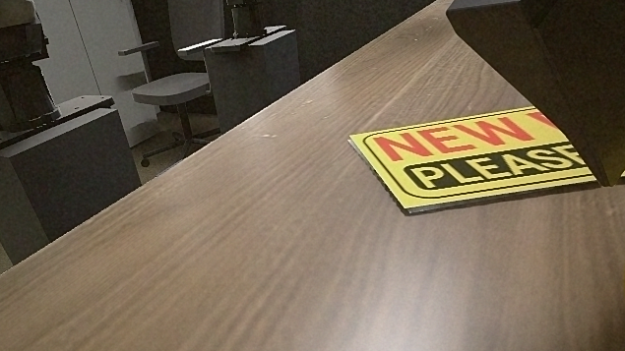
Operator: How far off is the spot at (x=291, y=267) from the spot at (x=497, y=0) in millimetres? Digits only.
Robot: 118
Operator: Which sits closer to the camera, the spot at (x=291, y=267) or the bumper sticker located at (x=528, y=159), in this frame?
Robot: spot at (x=291, y=267)
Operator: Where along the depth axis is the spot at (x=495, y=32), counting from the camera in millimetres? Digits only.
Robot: 113
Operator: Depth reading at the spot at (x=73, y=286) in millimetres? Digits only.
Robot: 165
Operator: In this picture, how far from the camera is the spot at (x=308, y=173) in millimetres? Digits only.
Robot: 250
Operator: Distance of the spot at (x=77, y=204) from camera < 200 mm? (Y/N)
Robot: N
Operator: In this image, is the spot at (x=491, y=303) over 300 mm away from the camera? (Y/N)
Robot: N
